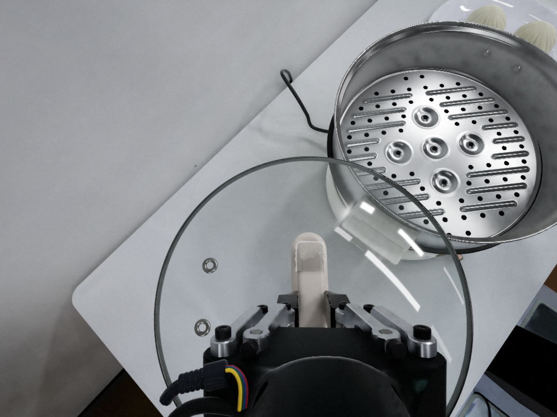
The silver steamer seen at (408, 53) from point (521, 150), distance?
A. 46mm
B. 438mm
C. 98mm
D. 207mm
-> D
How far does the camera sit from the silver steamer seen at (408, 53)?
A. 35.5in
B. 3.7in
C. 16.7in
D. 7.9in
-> C
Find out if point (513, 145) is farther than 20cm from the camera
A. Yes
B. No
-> A
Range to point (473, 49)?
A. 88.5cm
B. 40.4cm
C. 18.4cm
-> B
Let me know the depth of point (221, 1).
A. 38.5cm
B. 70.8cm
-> A
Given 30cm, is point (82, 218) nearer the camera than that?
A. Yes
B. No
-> B
